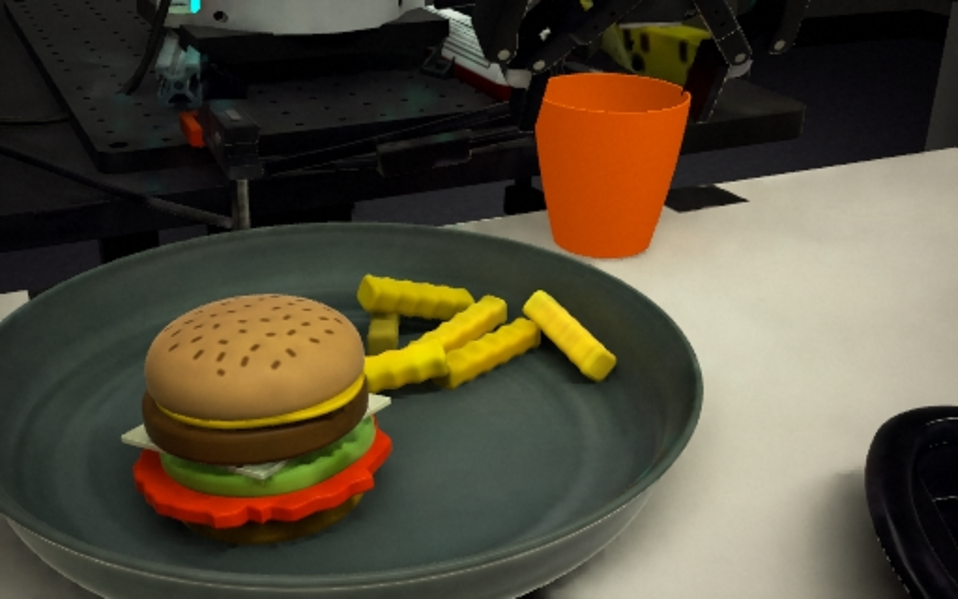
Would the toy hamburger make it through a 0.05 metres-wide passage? nope
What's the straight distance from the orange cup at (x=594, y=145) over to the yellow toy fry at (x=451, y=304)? Somewhere around 0.117 metres.
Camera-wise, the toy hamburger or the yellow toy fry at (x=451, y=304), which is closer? Closer: the toy hamburger
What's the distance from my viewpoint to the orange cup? About 0.536 metres from the camera.
